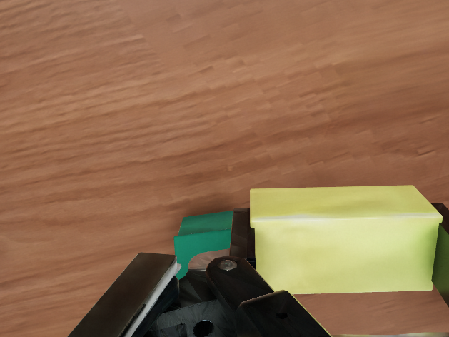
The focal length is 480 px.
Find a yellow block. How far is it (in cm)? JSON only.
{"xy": [314, 260], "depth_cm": 15.4}
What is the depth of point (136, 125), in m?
0.240
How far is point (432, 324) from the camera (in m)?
0.291
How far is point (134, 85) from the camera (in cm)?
23.3
